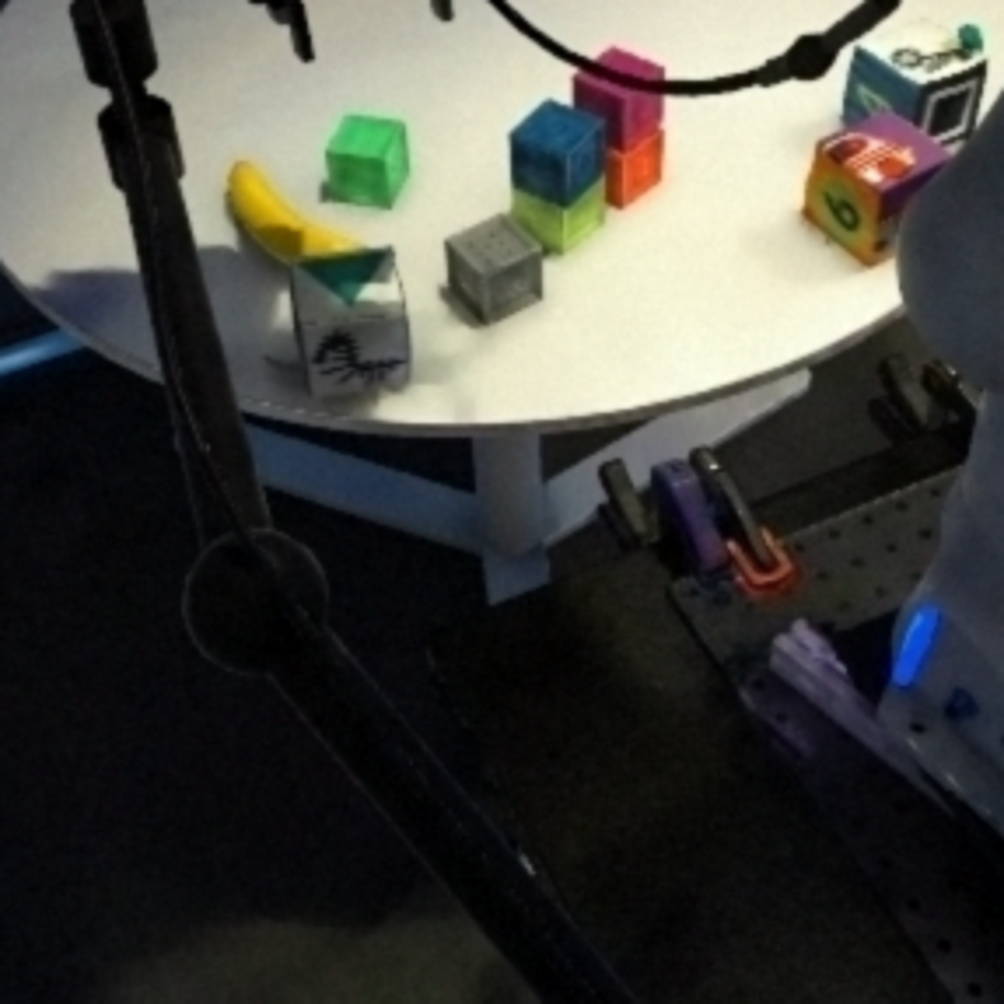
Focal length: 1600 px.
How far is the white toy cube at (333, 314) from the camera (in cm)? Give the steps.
True span: about 10.5 cm
Edge pixels: (326, 252), (342, 394)
Apparent span = sqrt((342 - 326)^2 + (394 - 252)^2) = 143 px
Distance from the camera = focal length * true span / apparent span = 1600 * 10.5 / 143 = 117.5 cm
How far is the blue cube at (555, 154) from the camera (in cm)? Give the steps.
True span: about 7.4 cm
Edge pixels: (538, 199), (573, 109)
Apparent span = sqrt((573 - 538)^2 + (199 - 109)^2) = 97 px
Distance from the camera = focal length * true span / apparent span = 1600 * 7.4 / 97 = 122.1 cm
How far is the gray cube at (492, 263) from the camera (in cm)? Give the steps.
True span: about 7.5 cm
Edge pixels: (473, 224), (516, 310)
Apparent span = sqrt((516 - 473)^2 + (310 - 224)^2) = 96 px
Distance from the camera = focal length * true span / apparent span = 1600 * 7.5 / 96 = 125.0 cm
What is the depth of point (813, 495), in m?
1.054
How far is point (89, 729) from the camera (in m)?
1.872
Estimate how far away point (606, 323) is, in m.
1.224
